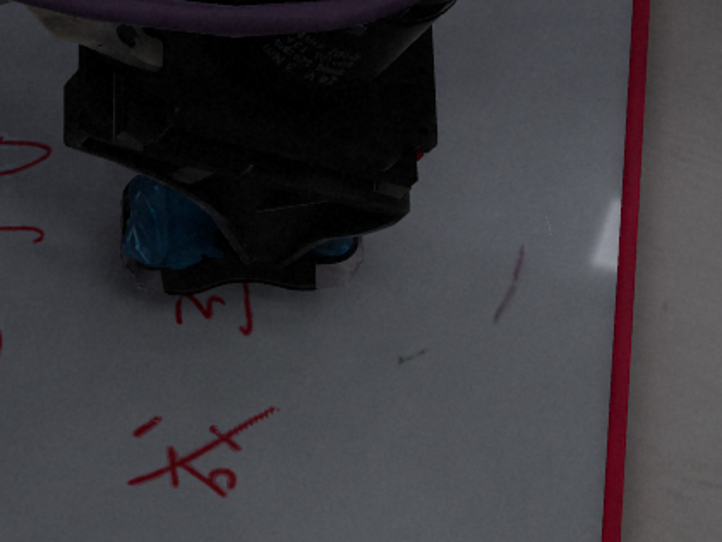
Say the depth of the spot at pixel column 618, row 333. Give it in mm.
Around 790 mm.
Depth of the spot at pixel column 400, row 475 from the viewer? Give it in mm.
Around 764 mm.
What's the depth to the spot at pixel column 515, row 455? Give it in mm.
Around 769 mm.
